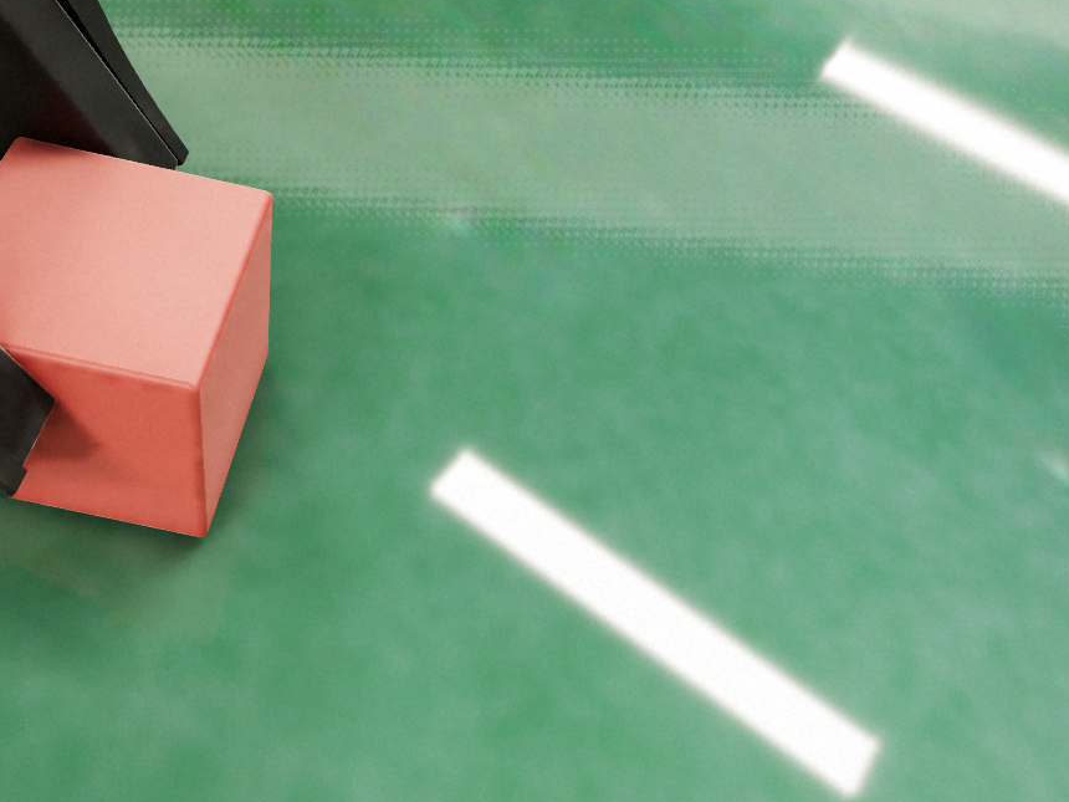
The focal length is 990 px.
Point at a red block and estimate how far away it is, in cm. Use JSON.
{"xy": [158, 358], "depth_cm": 11.5}
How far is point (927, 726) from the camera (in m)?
0.14
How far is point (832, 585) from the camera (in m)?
0.15
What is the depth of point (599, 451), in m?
0.16
